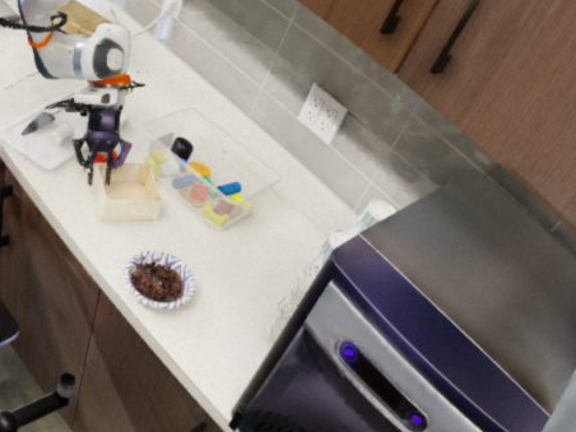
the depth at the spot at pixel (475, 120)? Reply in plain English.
Depth: 0.86 metres.

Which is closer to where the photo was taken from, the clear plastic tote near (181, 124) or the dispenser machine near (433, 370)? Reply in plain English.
The dispenser machine is the nearer one.

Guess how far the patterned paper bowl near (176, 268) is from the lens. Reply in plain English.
It's 1.24 metres away.

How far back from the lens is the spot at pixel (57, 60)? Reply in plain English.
About 1.13 metres from the camera.

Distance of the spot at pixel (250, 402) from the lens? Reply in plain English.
The depth is 0.99 metres.

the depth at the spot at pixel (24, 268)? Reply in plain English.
The camera is 1.48 metres from the spot at pixel (24, 268).

